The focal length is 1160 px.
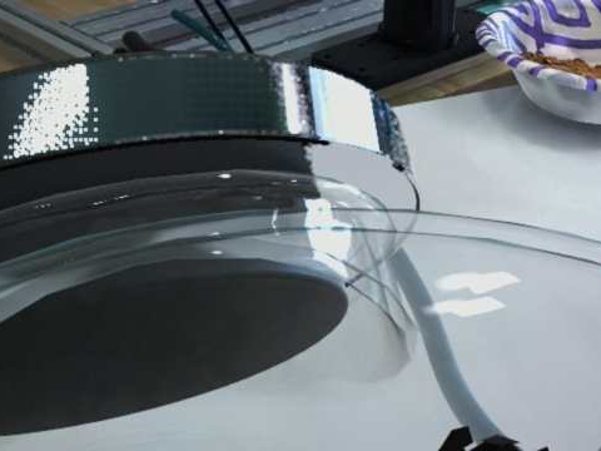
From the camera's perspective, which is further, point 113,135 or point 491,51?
point 491,51

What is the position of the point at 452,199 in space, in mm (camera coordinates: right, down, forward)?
(76, -13, 576)

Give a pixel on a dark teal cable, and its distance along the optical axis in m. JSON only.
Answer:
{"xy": [209, 38], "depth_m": 0.911}

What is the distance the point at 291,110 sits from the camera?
0.179m

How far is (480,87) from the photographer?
106.1cm

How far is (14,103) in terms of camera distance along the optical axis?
16.3cm

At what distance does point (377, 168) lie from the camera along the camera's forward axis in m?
0.200

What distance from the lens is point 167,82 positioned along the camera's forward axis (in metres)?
0.169

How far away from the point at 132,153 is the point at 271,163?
2.6 centimetres

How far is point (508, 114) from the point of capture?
26.42 inches

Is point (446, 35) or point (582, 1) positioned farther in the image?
point (446, 35)

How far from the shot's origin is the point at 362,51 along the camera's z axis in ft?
3.220

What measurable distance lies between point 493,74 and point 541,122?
0.418 meters

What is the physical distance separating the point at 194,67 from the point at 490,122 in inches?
19.91

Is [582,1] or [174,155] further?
[582,1]

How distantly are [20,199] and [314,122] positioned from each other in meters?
0.047

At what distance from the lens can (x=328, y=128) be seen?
0.184 metres

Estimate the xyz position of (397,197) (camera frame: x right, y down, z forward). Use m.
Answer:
(0.018, -0.005, 0.217)
